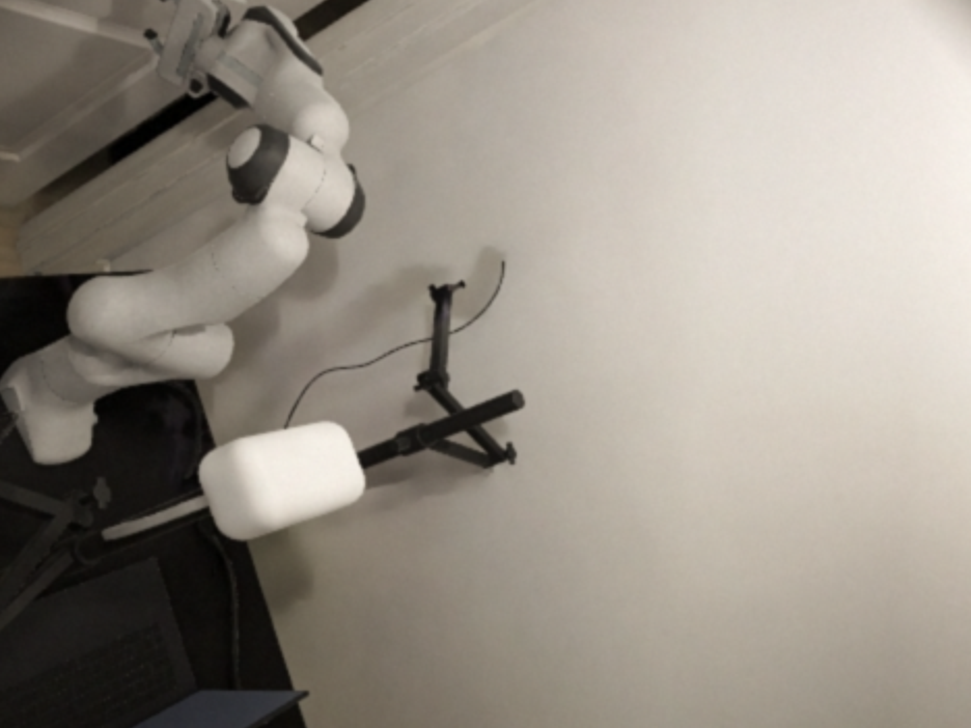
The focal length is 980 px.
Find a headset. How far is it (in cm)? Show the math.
Location: (247, 492)
Endpoints: (103, 535), (354, 452)
Size in the image = √((354 − 103)² + (535 − 452)²) = 264 px
Physical size ≈ 28.5 cm
Depth = focal length × physical size ÷ size in the image = 980 × 28.5 ÷ 264 = 105.8 cm
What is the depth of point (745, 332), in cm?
166.6
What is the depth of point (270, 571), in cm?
210.6
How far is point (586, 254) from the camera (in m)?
1.843
